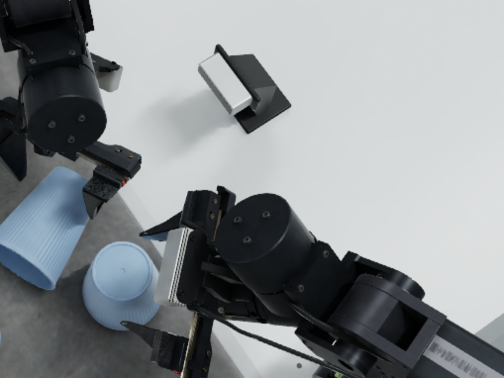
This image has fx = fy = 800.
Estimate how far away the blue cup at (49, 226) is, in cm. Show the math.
Physical size ~ 7.0 cm
Opposite edges: (22, 201), (73, 249)
Size in the image = sqrt((73 - 22)**2 + (249 - 201)**2) = 70 px
Depth = focal length * physical size / size in the image = 800 * 7.0 / 70 = 80.0 cm
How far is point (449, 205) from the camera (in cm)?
85.2
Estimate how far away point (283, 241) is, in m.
0.549
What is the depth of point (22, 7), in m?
0.598
